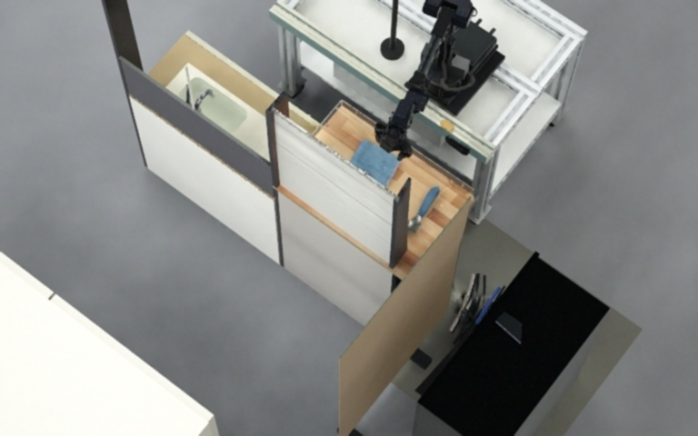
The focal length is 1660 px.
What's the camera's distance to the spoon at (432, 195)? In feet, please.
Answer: 12.3 feet
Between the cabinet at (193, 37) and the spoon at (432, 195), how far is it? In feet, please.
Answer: 2.4 feet
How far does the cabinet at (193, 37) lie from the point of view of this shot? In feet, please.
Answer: 13.2 feet
